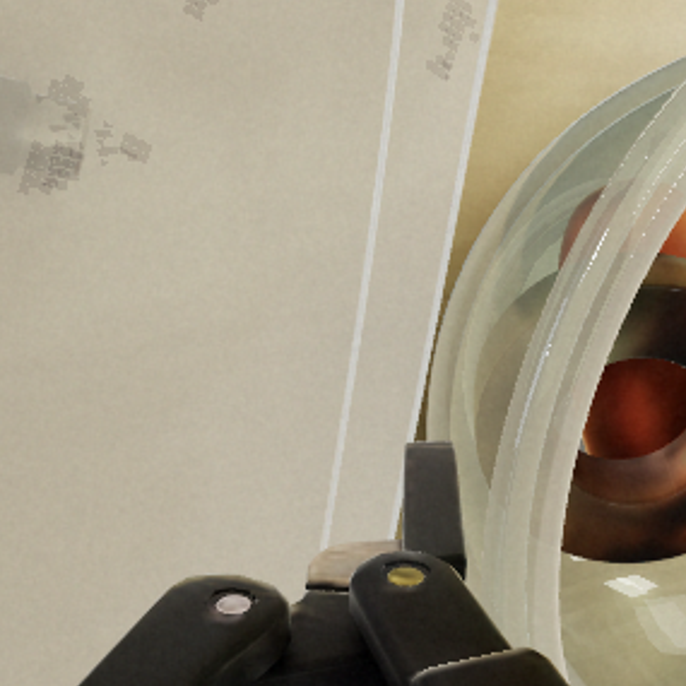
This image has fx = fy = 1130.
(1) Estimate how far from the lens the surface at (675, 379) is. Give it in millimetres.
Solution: 248 mm
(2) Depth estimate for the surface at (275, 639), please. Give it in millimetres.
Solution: 114 mm
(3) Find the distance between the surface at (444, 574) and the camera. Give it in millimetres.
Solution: 122 mm
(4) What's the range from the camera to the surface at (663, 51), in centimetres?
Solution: 25.8 cm
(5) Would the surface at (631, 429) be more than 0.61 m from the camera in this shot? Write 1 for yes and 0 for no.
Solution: 0
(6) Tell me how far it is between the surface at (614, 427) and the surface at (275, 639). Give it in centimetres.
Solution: 15.3 cm
